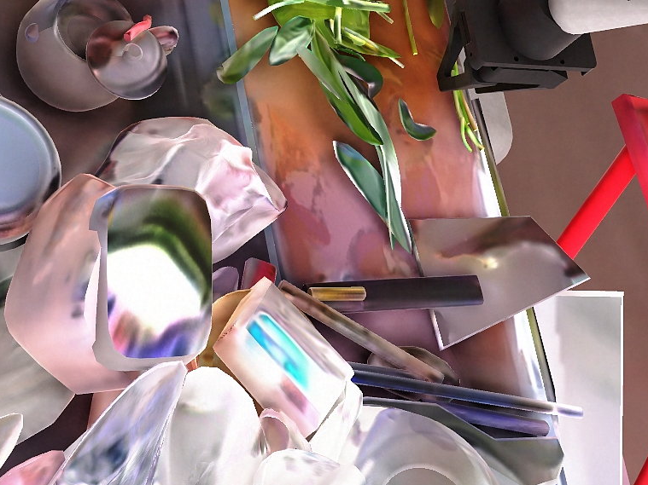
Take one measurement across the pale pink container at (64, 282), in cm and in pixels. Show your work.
Physical span ≈ 12.0 cm
Edges: (50, 195), (83, 393)
Span in pixels = √((83 - 50)² + (393 - 195)²) = 201 px
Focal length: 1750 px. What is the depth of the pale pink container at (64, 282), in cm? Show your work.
Depth = focal length × physical span / span in pixels = 1750 × 12.0 / 201 = 104.5 cm
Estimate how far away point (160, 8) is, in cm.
124.6
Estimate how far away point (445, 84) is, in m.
1.310
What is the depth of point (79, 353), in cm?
100.5
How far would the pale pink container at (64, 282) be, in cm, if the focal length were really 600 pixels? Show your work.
Depth = focal length × physical span / span in pixels = 600 × 12.0 / 201 = 35.8 cm
